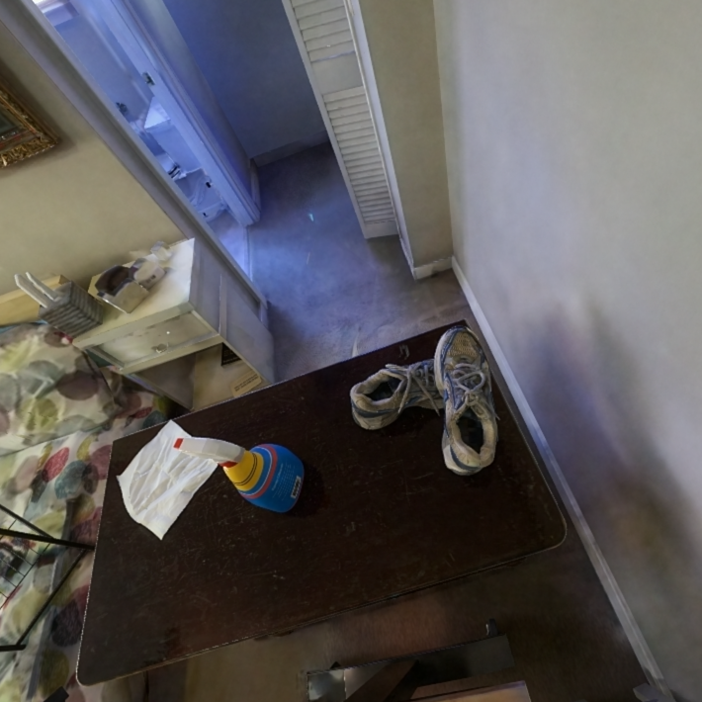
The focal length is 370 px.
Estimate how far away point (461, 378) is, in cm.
64.6
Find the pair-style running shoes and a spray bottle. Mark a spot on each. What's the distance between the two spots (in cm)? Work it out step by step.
Pair-style running shoes: pixel (462, 448), depth ≈ 61.0 cm
Spray bottle: pixel (266, 479), depth ≈ 63.6 cm
Gap in the image plane ≈ 33.5 cm
Depth gap = 63.6 − 61.0 = 2.6 cm
Distance = √(gap in the image plane² + depth gap²) = √(33.5² + 2.6²) = 33.6 cm
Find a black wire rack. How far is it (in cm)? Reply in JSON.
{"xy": [47, 538], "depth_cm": 109.1}
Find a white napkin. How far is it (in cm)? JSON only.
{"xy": [146, 496], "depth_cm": 81.9}
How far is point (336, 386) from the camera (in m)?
0.850
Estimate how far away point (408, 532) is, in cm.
66.3
